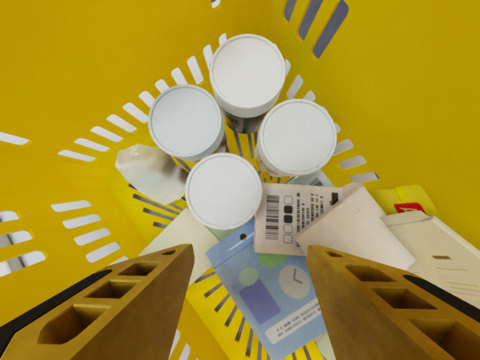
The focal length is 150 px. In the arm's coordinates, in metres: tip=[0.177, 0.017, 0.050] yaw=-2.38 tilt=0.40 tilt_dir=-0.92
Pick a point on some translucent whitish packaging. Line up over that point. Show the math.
Translucent whitish packaging: at (149, 174)
Where the gripper would land: (245, 226)
Error right in the picture ≈ -0.079 m
Error up in the picture ≈ 0.048 m
Picture right, in the arm's axes = (cos(yaw), sin(yaw)) = (cos(-2.38), sin(-2.38)) = (-0.724, -0.690)
Picture up, in the arm's axes = (-sin(yaw), cos(yaw)) = (0.690, -0.724)
Move = error right × picture right + error up × picture up = -0.079 × (-0.724, -0.690) + 0.048 × (0.690, -0.724) = (0.090, 0.020) m
New position = tip + move = (0.177, 0.017) + (0.090, 0.020) = (0.267, 0.037) m
Length of the move = √(0.090² + 0.020²) = 0.092 m
Lined up before the move (within 0.02 m)? 0.092 ≥ 0.02, so no
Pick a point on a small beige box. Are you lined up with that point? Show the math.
Small beige box: at (305, 206)
Where the gripper would land: (245, 226)
Error right in the picture ≈ 0.049 m
Error up in the picture ≈ 0.018 m
Picture right, in the arm's axes = (cos(yaw), sin(yaw)) = (cos(-2.38), sin(-2.38)) = (-0.724, -0.690)
Picture up, in the arm's axes = (-sin(yaw), cos(yaw)) = (0.690, -0.724)
Move = error right × picture right + error up × picture up = 0.049 × (-0.724, -0.690) + 0.018 × (0.690, -0.724) = (-0.023, -0.047) m
New position = tip + move = (0.177, 0.017) + (-0.023, -0.047) = (0.154, -0.030) m
Length of the move = √((-0.023)² + (-0.047)²) = 0.052 m
Lined up (within 0.02 m)? 0.052 ≥ 0.02, so no
